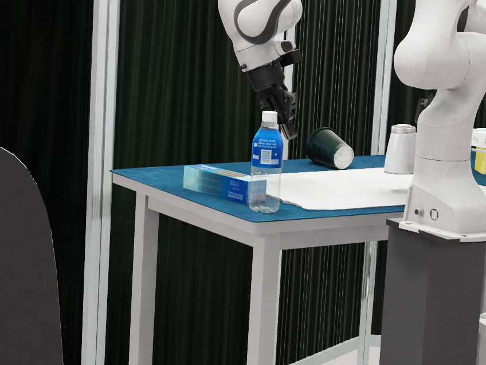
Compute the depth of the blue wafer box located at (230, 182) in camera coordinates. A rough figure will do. Roughly 3.6 m
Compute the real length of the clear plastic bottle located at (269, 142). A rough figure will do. Roughly 0.2 m
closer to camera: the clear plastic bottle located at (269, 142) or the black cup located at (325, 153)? The clear plastic bottle
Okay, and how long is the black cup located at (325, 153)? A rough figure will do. Roughly 0.1 m
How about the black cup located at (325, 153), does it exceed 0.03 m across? Yes
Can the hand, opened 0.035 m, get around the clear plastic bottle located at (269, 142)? No
